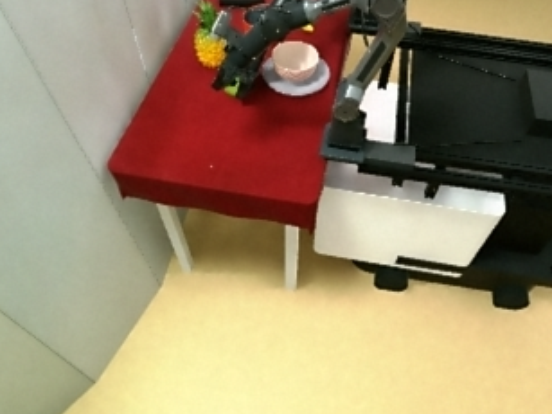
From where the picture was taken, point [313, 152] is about 1.3m away.
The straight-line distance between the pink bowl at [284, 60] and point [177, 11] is 0.5m.
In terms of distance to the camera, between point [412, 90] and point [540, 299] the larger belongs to point [540, 299].
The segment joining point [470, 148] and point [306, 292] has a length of 0.9m.
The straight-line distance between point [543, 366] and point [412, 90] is 1.2m.
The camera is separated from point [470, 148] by 1.3m.
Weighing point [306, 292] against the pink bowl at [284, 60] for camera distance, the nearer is the pink bowl at [284, 60].
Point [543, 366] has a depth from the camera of 1.7m.
